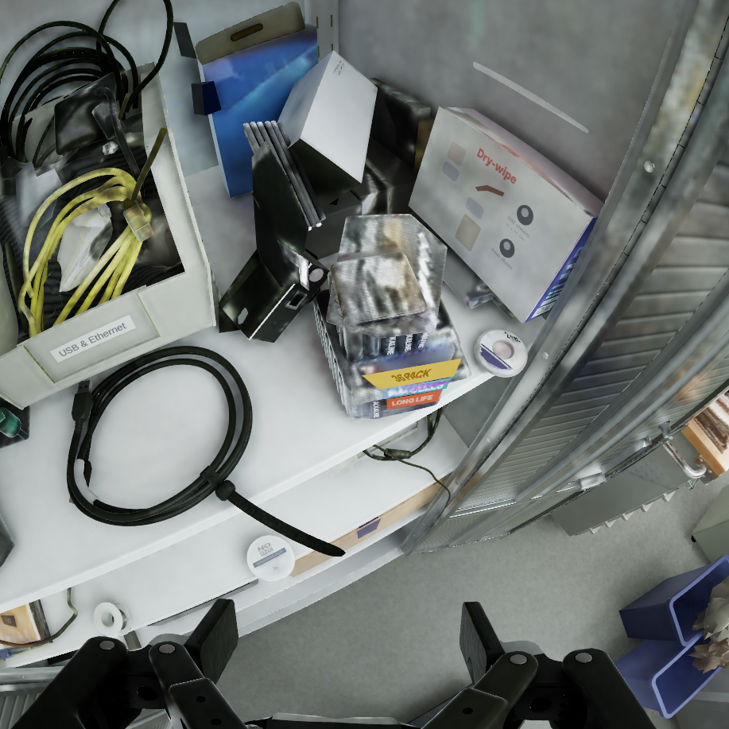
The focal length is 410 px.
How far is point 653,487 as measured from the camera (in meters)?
0.851

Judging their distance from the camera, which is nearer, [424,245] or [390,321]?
[390,321]

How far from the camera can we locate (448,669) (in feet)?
3.855

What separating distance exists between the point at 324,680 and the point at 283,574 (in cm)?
106.8

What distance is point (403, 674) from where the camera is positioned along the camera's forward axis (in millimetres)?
1170

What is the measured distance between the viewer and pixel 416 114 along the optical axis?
343mm

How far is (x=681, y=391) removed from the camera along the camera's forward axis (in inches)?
16.02

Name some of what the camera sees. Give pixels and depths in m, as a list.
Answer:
- black coiled cable [82, 494]: 0.227 m
- white box [521, 238]: 0.263 m

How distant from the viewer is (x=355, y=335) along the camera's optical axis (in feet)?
0.777

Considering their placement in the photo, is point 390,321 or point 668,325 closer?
point 390,321

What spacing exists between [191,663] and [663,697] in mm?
1689

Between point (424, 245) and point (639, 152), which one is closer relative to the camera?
point (639, 152)

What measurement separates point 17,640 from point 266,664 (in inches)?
40.83

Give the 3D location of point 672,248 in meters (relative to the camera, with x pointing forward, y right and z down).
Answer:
(0.205, 0.196, -0.072)

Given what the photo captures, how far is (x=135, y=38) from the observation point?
30.0cm

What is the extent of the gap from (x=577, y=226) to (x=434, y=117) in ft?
0.694

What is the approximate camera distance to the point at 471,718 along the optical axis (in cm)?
6.6

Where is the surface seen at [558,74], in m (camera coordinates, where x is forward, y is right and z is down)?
(0.212, 0.133, -0.198)
